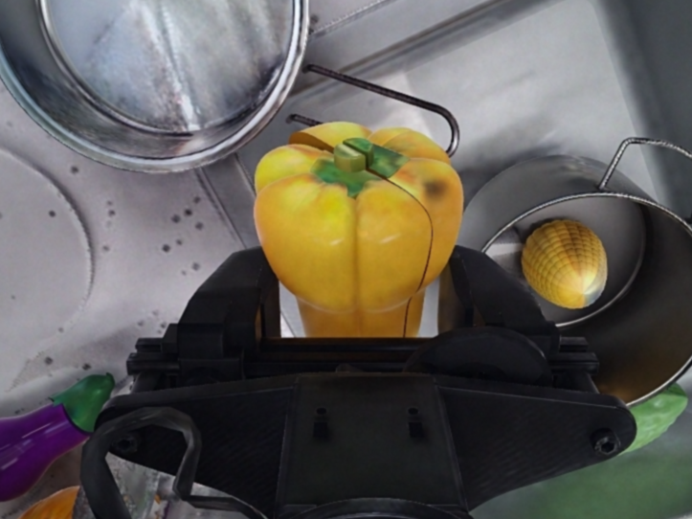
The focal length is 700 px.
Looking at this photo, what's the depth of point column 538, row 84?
It's 11.8 inches away.
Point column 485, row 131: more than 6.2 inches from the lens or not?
yes
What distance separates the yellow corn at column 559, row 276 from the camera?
It's about 11.5 inches away.
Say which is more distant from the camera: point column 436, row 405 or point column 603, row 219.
It would be point column 603, row 219.
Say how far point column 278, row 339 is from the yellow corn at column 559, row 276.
It's about 6.7 inches.
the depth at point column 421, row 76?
The depth is 11.8 inches.
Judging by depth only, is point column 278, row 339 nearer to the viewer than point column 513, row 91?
yes
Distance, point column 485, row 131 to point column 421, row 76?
Around 1.5 inches.
